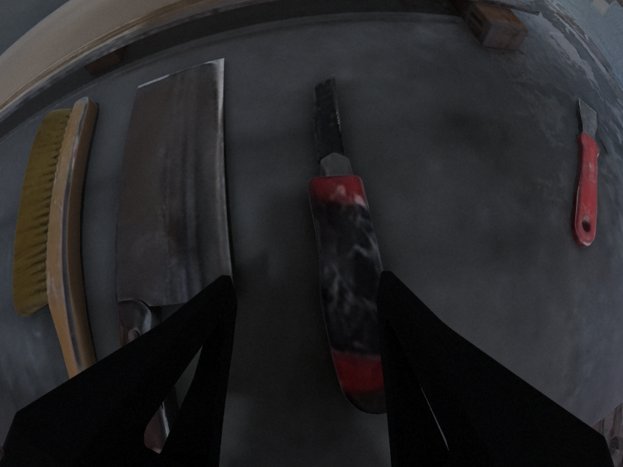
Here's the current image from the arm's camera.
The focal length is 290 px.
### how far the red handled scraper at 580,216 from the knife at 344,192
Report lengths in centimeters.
19.9 centimetres

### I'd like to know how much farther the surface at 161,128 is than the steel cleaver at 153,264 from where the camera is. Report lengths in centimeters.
3.2 centimetres

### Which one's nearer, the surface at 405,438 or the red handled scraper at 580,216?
the surface at 405,438

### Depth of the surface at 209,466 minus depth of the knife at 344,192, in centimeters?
-10.8 centimetres

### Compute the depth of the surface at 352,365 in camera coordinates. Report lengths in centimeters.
14.4 centimetres

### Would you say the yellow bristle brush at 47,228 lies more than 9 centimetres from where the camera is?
yes

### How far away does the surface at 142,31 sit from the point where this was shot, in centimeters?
20.3 centimetres

